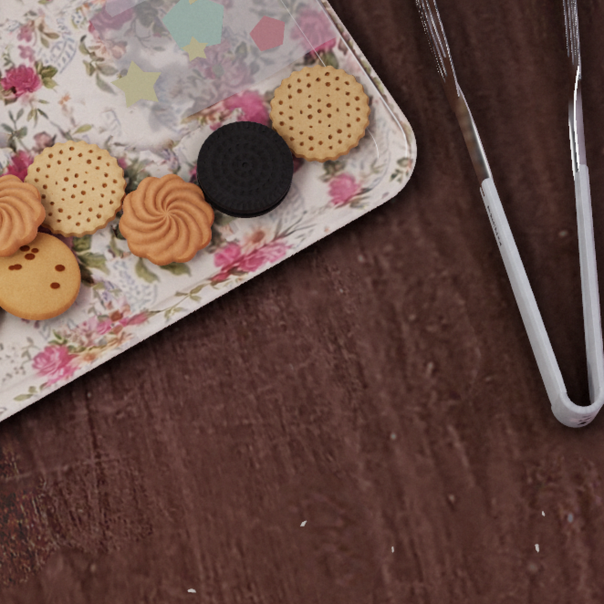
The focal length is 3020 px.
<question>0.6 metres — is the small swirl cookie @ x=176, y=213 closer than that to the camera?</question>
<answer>nope</answer>
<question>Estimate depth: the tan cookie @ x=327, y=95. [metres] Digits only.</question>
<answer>1.42</answer>
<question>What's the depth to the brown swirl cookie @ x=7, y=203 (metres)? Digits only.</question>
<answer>1.39</answer>
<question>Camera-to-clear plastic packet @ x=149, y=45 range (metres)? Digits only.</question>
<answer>1.43</answer>
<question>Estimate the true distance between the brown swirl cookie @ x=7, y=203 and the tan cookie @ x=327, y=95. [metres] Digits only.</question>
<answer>0.16</answer>
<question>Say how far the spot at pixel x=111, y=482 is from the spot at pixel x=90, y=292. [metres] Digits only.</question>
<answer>0.09</answer>
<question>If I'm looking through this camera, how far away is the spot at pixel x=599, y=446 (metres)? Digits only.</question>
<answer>1.39</answer>
